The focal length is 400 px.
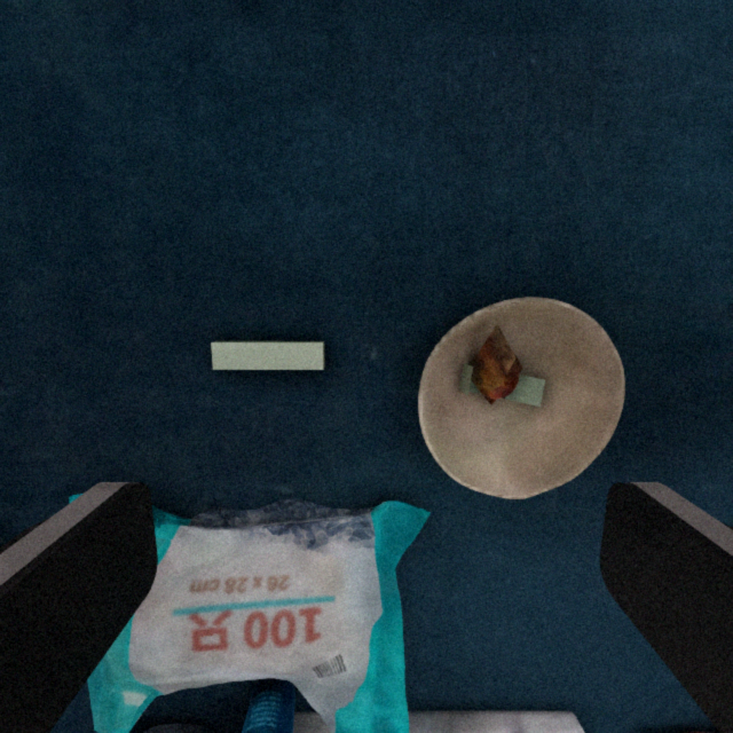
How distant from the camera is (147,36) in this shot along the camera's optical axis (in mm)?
247

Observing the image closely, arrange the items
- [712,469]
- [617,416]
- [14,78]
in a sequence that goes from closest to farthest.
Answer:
[617,416] → [14,78] → [712,469]

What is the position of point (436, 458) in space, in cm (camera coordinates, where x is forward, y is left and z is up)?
(23.3, -4.1, -5.3)

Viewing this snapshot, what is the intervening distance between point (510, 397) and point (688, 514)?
0.22 metres

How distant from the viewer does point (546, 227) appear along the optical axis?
0.875ft

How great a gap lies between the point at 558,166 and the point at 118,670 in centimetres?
43.9

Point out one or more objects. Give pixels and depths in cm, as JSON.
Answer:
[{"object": "brown wrapper", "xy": [498, 372], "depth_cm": 25.4}, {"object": "beige bowl", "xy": [535, 439], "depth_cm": 26.5}]

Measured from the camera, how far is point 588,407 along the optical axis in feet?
0.82

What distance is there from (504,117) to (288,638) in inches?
14.35

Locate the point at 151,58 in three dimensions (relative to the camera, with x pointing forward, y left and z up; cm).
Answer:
(24.9, 13.3, 19.0)

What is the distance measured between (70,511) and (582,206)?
304 mm

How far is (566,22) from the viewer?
244 mm

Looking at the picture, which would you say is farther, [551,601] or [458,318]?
[551,601]

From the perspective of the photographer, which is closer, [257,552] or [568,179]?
[568,179]

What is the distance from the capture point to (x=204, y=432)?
0.968 ft

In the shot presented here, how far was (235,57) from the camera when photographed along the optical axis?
0.816ft

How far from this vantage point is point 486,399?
278 mm

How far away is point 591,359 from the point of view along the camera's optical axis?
24.3cm
